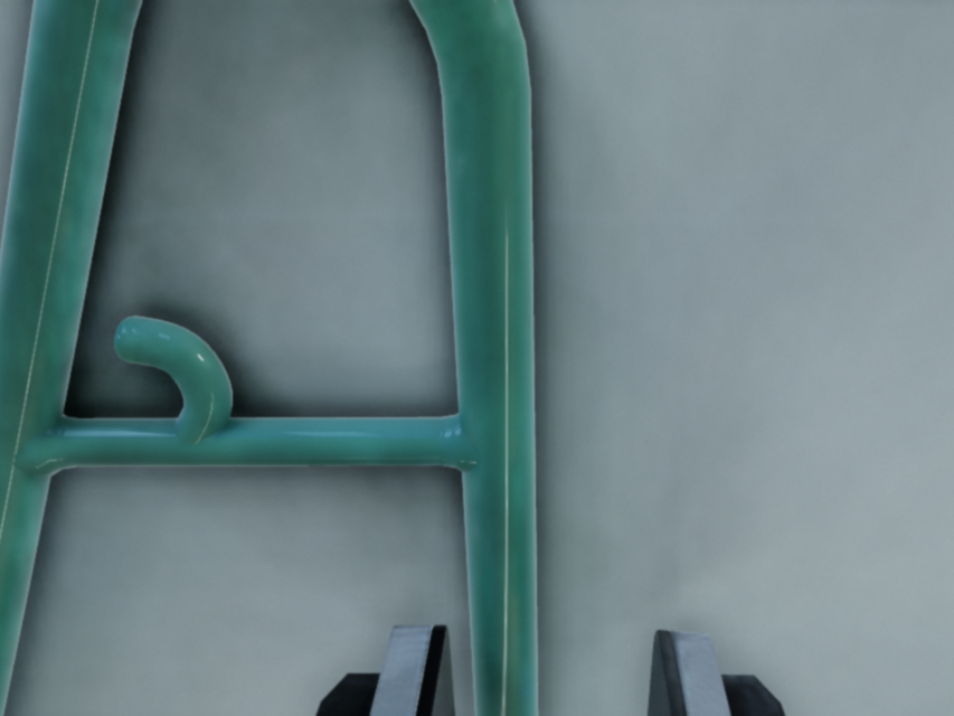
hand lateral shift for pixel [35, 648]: 7.1 centimeters left
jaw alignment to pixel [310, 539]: 3.1 centimeters left; 1.4 centimeters up
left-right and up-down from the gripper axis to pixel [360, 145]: 2.0 centimeters left; 6.4 centimeters up
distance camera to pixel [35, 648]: 11.9 centimeters
